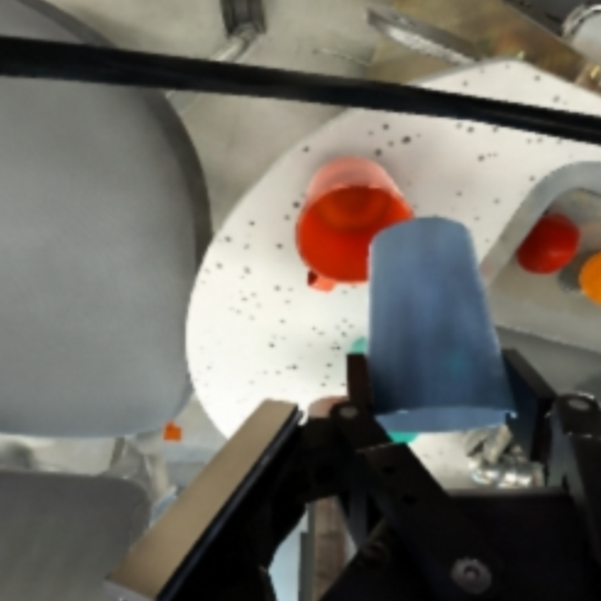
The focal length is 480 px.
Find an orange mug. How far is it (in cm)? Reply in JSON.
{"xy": [345, 194], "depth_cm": 25.6}
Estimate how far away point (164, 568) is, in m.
0.074
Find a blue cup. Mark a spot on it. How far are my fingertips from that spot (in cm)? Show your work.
Where the fingertips would meet: at (429, 368), depth: about 17.1 cm
Blue cup: at (418, 394), depth: about 13.6 cm
Ahead = object depth - fingertip depth = 13.6 - 17.1 = -3.5 cm
Right of the fingertips: about -0.9 cm
Down from the fingertips: about 0.5 cm
Distance = sqrt(ahead^2 + right^2 + down^2) = sqrt((-3.5)^2 + (-0.9)^2 + 0.5^2) = 3.6 cm
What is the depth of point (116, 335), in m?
0.443
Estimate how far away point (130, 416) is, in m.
0.535
